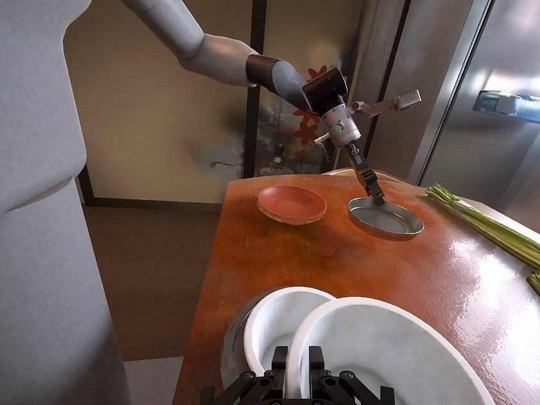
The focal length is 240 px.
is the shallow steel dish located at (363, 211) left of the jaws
no
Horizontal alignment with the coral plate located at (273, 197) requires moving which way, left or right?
Looks like left.
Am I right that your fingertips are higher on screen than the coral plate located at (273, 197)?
No.
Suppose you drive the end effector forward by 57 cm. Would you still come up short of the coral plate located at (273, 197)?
no
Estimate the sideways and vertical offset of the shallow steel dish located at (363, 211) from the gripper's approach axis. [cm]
You'd move 13.0 cm right and 10.9 cm up.
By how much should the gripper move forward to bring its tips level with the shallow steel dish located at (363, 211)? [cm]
Estimated 34.2 cm.
